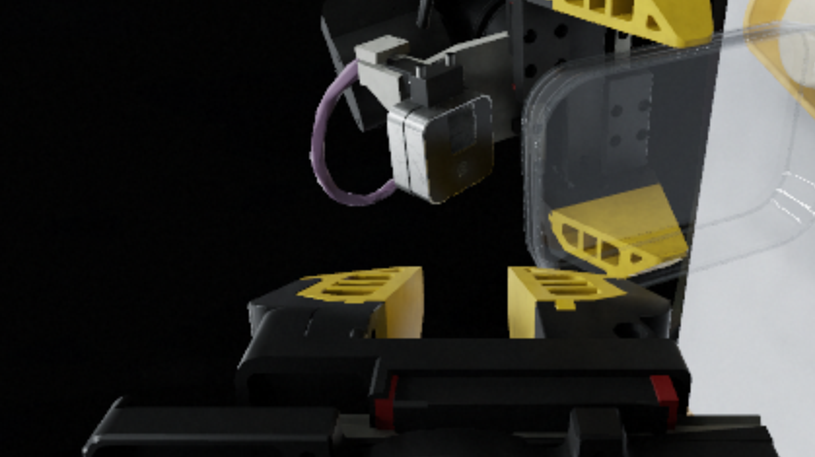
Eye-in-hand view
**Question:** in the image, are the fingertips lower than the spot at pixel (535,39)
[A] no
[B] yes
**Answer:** [B]

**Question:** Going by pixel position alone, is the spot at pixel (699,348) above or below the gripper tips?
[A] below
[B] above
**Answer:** [A]

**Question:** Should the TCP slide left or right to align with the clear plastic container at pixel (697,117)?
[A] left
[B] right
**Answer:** [B]

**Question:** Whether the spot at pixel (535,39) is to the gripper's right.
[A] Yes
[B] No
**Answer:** [A]

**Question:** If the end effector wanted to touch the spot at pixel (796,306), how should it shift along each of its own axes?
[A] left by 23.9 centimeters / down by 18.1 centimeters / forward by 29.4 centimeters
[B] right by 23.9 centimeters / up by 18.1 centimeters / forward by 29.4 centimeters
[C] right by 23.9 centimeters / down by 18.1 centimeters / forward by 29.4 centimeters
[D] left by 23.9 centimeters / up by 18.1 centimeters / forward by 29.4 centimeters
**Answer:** [C]

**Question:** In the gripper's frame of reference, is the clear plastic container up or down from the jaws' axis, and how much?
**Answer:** up by 1.9 centimeters

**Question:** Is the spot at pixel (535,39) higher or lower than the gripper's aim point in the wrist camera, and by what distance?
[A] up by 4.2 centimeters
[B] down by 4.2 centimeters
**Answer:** [A]

